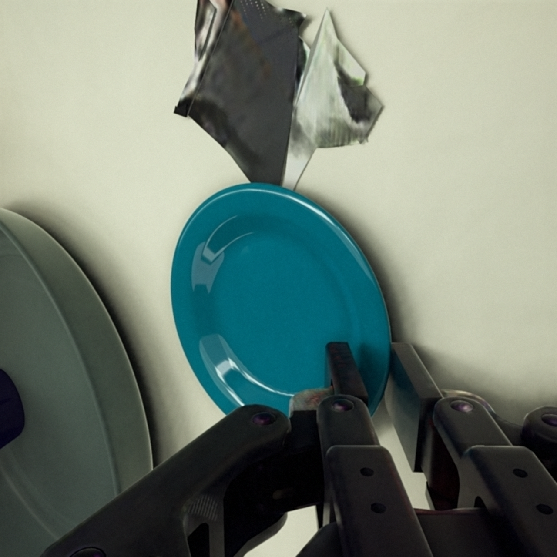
**Question:** Pick the nearer of the point at (x=206, y=207) and the point at (x=152, y=316).
**Answer:** The point at (x=206, y=207)

**Question:** Ranking the point at (x=171, y=556) and the point at (x=332, y=180) by distance from the camera, which comes out farther?
**Answer:** The point at (x=332, y=180)

**Question:** What's the camera's distance to the point at (x=303, y=312)?
**Answer:** 189 millimeters

**Question:** How far is the point at (x=171, y=556) located from the point at (x=206, y=207)?
**Answer:** 135 millimeters

